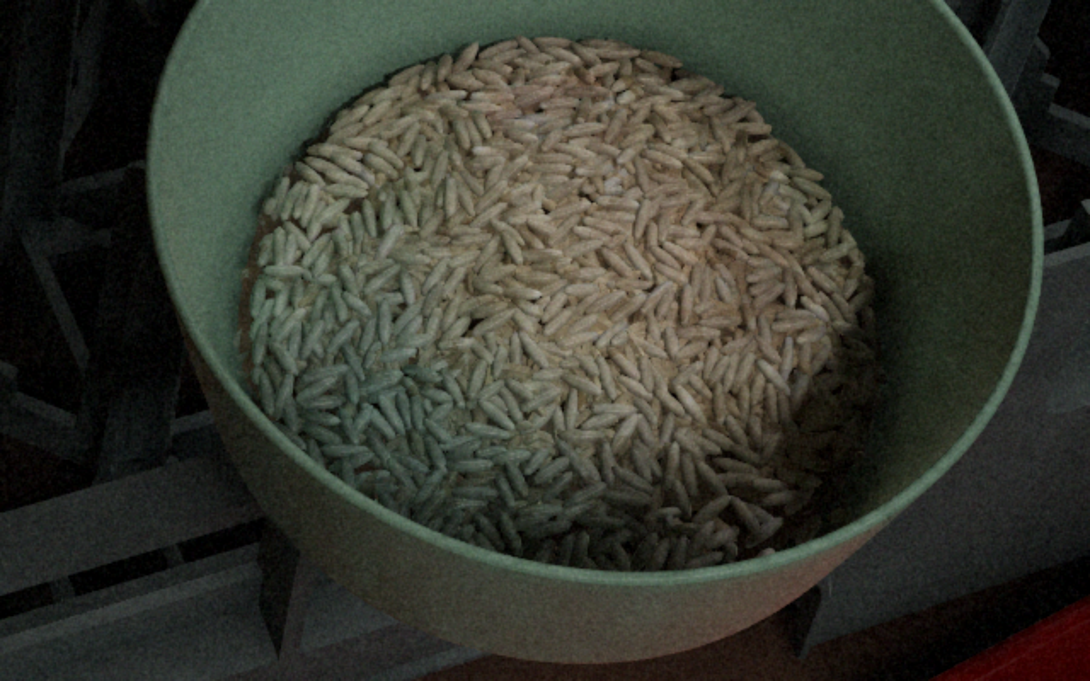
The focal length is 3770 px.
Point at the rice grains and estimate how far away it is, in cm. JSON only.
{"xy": [605, 394], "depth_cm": 52.0}
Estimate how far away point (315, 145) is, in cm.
53.6
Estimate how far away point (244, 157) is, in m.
0.527
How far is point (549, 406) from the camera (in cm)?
51.8
